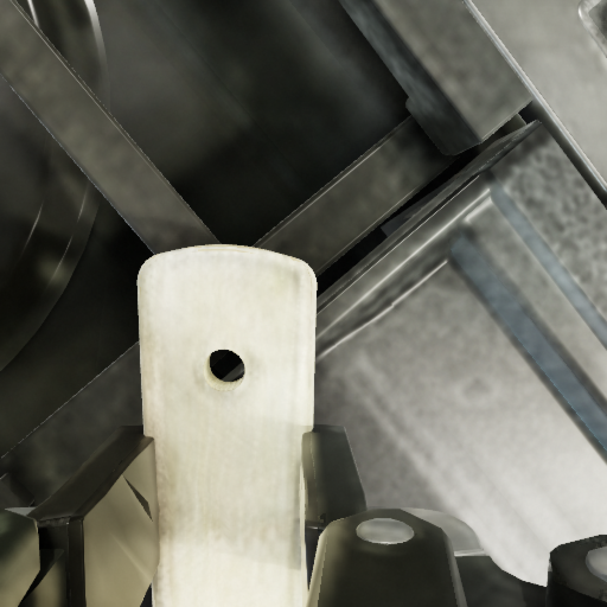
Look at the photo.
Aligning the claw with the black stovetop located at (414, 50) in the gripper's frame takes 3.2 centimeters to the right and 7.4 centimeters up.
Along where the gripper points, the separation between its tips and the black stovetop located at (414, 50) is 1.9 centimeters.
